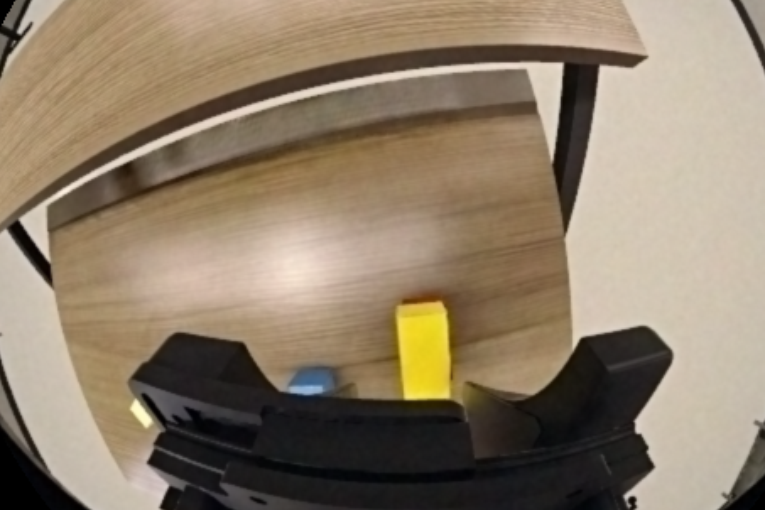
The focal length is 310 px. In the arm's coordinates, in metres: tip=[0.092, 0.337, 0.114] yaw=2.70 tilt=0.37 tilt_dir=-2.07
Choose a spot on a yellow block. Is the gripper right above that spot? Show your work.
Yellow block: pixel (431, 331)
Spot straight below the gripper: (408, 369)
Gap right in the image ≈ 0.014 m
Gap up in the image ≈ 0.024 m
Image right, in the arm's axes = (cos(yaw), sin(yaw)) = (cos(2.70), sin(2.70)) = (-0.904, 0.427)
Image up, in the arm's axes = (-sin(yaw), cos(yaw)) = (-0.427, -0.904)
Move = gap right * image right + gap up * image up = 0.014 * (-0.904, 0.427) + 0.024 * (-0.427, -0.904) = (-0.023, -0.016) m
Target = tip + move = (0.092, 0.337) + (-0.023, -0.016) = (0.069, 0.321) m
Distance to move = sqrt((-0.023)^2 + (-0.016)^2) = 0.028 m
Lined up (within 0.02 m)? 0.028 >= 0.02, so no
